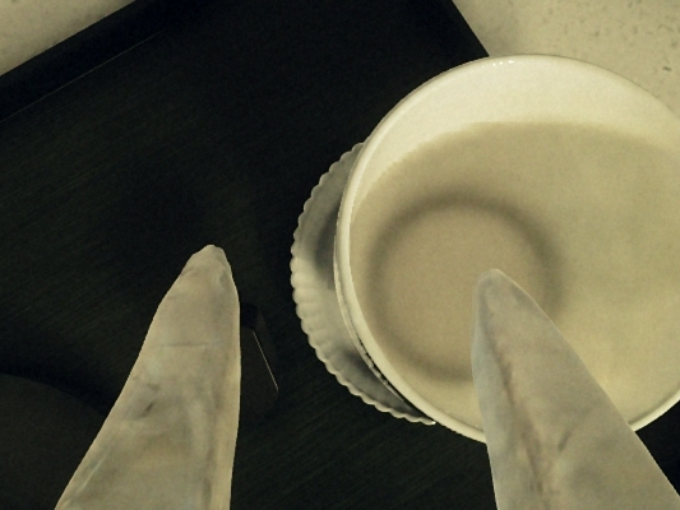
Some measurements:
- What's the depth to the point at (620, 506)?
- It's roughly 0.083 m from the lens.
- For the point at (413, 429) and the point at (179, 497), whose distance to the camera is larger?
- The point at (413, 429), I'd say.
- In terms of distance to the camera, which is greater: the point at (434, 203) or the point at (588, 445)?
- That would be the point at (434, 203).
